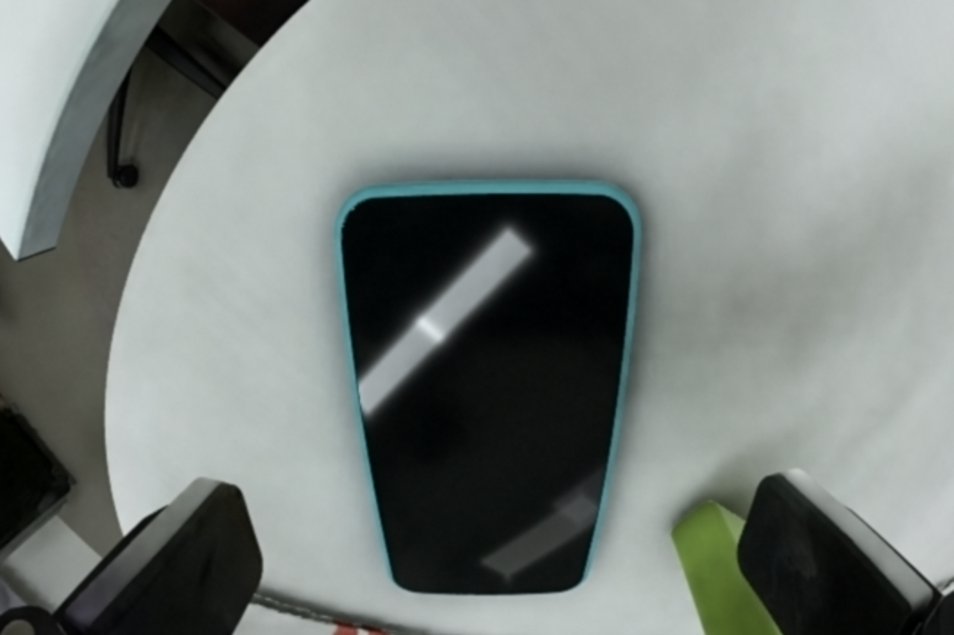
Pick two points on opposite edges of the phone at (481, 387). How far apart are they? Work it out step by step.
Real size ≈ 6.9 cm
Endpoints: (351, 387), (624, 387)
Size in the image = 624 - 351 = 273 px
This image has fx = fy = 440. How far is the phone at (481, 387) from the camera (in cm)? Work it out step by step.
Distance from the camera = focal length * real size / size in the image = 440 * 6.9 / 273 = 11.1 cm
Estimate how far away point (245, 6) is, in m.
0.149
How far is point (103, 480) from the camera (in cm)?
113.3
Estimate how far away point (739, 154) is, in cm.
9.6
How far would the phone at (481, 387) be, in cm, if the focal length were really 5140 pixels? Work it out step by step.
Distance from the camera = focal length * real size / size in the image = 5140 * 6.9 / 273 = 129.9 cm
